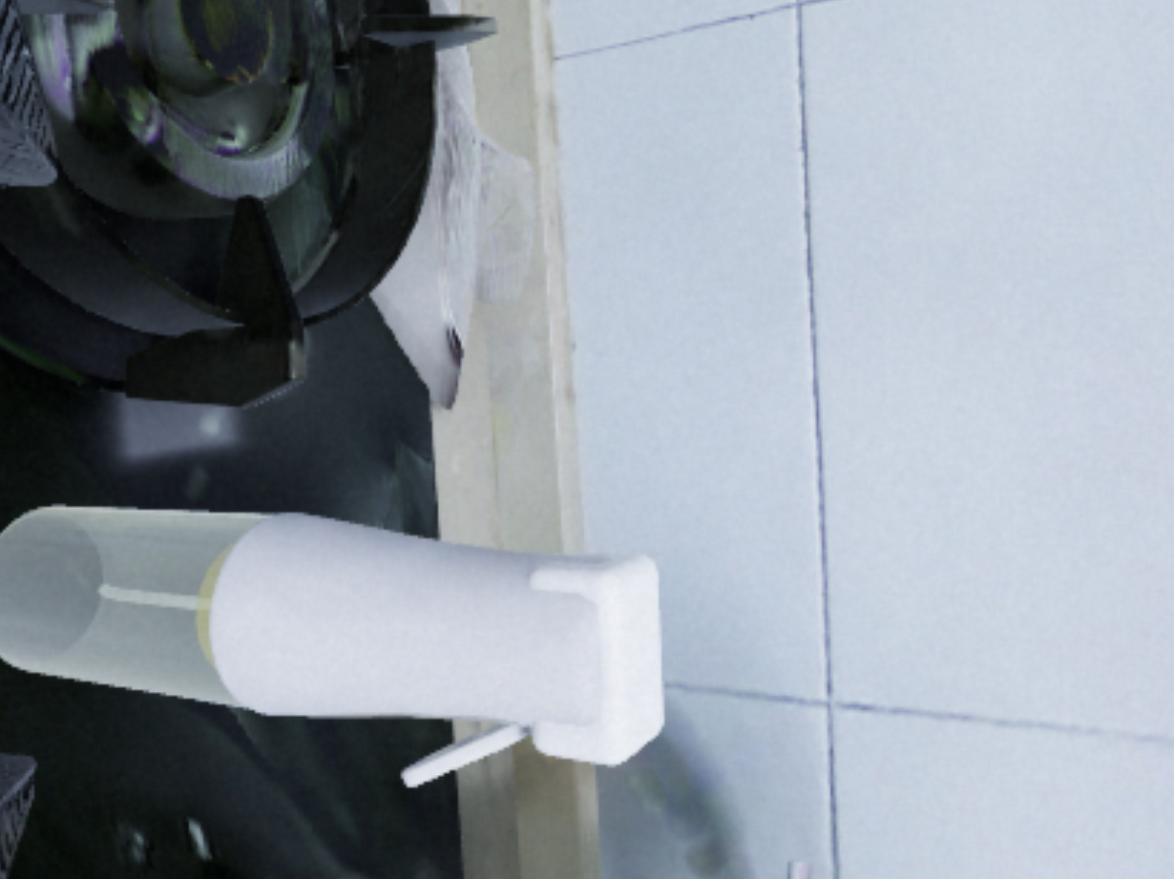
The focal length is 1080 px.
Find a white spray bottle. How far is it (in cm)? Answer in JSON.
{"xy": [133, 591], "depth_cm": 27.1}
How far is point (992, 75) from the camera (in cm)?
44.3
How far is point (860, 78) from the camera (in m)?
0.470
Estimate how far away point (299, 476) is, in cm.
42.8
